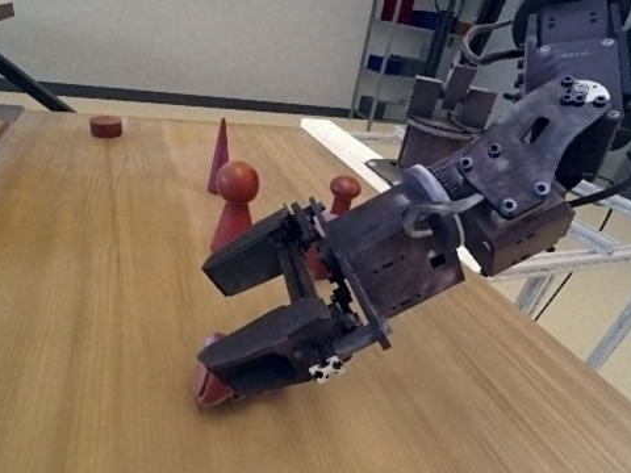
> Report the depth value at the short red cylinder @ column 109, row 126. Give it in centimeters.
The short red cylinder @ column 109, row 126 lies at roughly 47.0 centimeters from the camera.
> Estimate the real-world distance between the surface at column 605, row 192 and the short red cylinder @ column 109, row 126. Give it in centimeters.
The segment joining the surface at column 605, row 192 and the short red cylinder @ column 109, row 126 has a length of 49.8 centimeters.
> How far away does the surface at column 605, row 192 sit from the point where this was shot? Give it in centimeters.
The estimated depth of the surface at column 605, row 192 from the camera is 16.6 centimeters.
> how far is it the surface at column 142, row 229 to the surface at column 143, row 428
Give it in centimeters.
A straight line from the surface at column 142, row 229 to the surface at column 143, row 428 would be 18.0 centimeters long.
> How much distance separates the camera from the surface at column 299, row 279? Give it in centimeters.
The depth of the surface at column 299, row 279 is 16.7 centimeters.
> Tell me which of the surface at column 142, row 229 and the surface at column 143, row 428 is more distant from the lens.
Comparing how far the surface at column 142, row 229 and the surface at column 143, row 428 are from the camera, the farther is the surface at column 142, row 229.
> Camera distance of the surface at column 434, row 392? Give it in centimeters.
The photo places the surface at column 434, row 392 at a depth of 22.2 centimeters.
